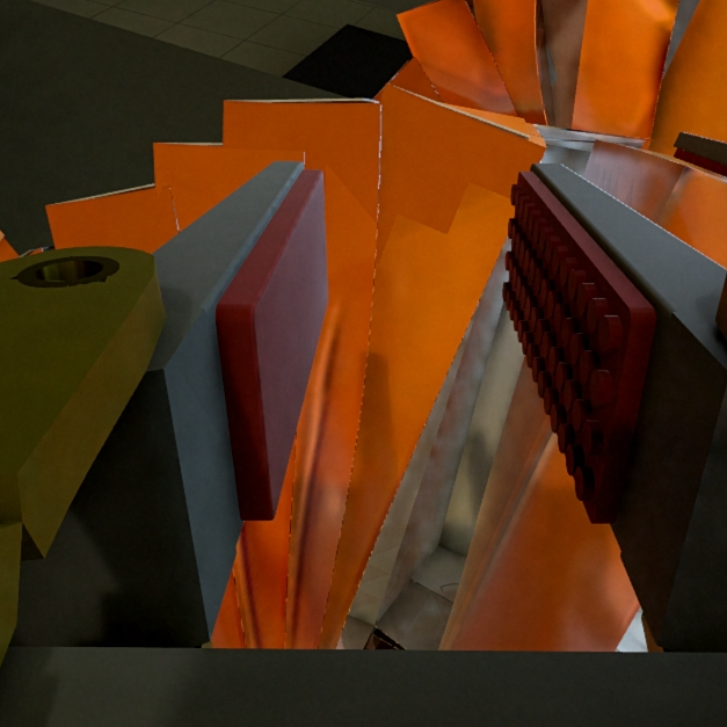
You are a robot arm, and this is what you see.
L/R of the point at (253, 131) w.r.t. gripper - Left.
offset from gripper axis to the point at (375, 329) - Left 1 centimetre, down 6 centimetres.
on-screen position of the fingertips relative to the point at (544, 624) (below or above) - Above.
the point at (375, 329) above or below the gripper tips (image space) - Below.
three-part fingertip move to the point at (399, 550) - Left 0 centimetres, down 20 centimetres, forward 15 centimetres.
